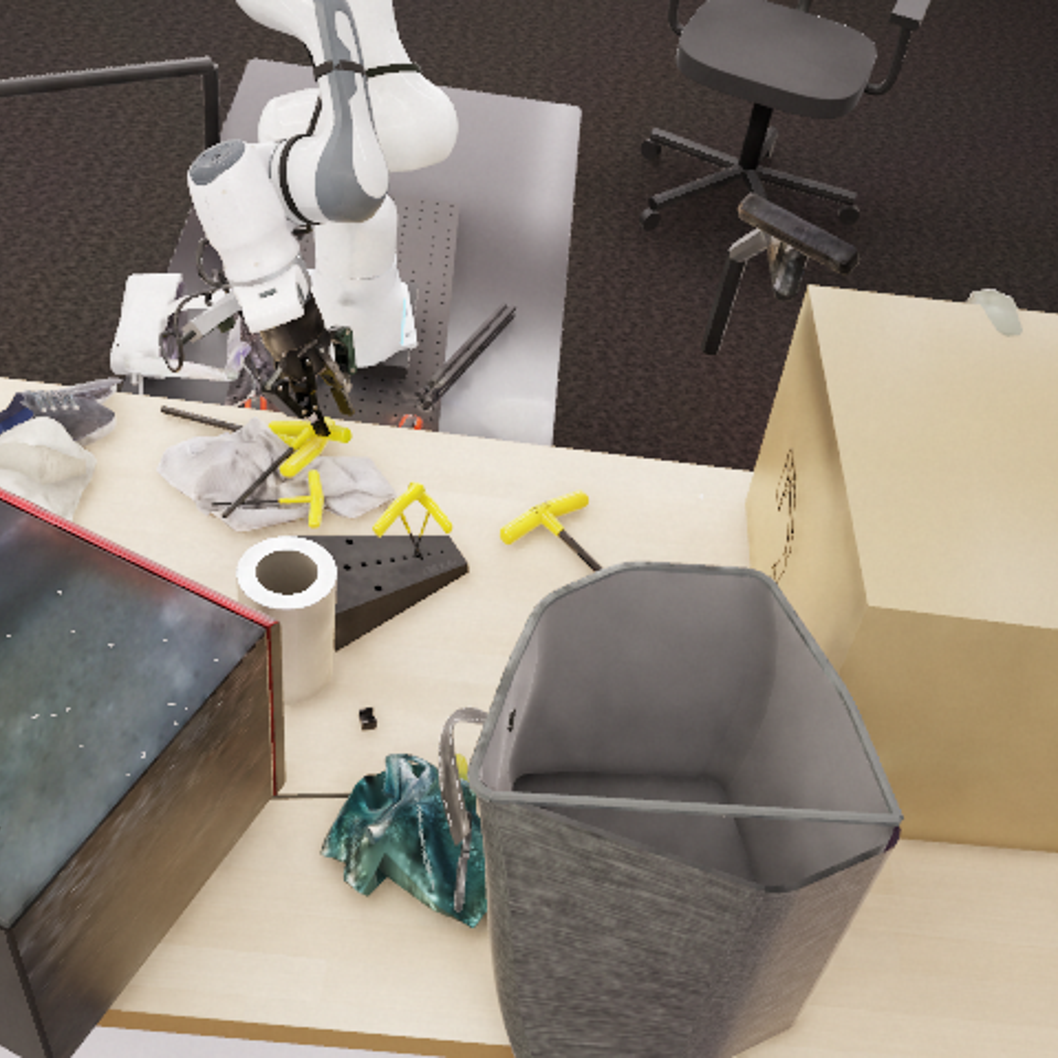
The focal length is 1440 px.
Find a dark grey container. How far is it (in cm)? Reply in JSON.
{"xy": [655, 708], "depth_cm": 144.6}
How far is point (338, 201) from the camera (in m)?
1.581
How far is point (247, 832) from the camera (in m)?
1.419
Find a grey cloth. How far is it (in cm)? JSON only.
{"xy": [223, 463], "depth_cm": 171.3}
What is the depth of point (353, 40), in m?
1.607
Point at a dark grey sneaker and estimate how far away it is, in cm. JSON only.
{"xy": [76, 400], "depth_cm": 174.8}
